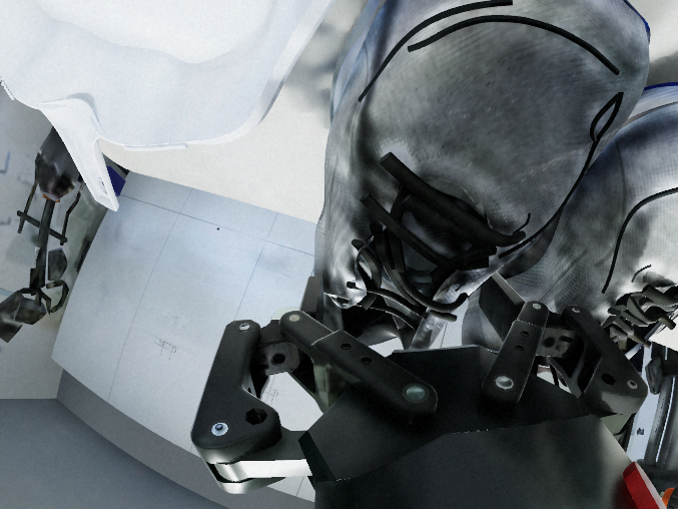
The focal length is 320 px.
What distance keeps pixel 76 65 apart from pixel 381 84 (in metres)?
0.20

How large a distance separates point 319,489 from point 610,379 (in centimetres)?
9.5

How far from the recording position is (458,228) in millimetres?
96

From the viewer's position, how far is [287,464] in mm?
68

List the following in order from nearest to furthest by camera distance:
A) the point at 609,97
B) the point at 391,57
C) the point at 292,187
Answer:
the point at 609,97
the point at 391,57
the point at 292,187

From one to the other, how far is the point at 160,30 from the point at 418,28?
0.15 m

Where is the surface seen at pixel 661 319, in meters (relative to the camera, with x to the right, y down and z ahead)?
(0.157, 0.030, 0.093)

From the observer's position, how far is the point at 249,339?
105 mm

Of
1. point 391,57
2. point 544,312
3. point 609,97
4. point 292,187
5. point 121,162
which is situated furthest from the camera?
point 121,162

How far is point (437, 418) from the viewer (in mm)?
72

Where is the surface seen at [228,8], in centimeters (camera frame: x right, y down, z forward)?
(-4.9, -11.3, 10.7)

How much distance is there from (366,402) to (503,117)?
0.271ft

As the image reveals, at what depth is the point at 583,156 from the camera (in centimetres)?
7.2

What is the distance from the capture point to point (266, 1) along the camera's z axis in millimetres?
102

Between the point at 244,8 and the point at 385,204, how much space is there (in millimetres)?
109

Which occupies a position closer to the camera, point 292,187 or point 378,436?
point 378,436

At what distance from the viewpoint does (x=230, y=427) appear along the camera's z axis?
0.226 ft

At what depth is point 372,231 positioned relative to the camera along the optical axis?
11.4 centimetres

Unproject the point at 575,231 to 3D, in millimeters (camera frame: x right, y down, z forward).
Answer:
(105, -11, 112)

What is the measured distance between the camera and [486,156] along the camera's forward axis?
7.7 cm

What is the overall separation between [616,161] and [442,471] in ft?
0.41

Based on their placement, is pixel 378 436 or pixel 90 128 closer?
pixel 378 436
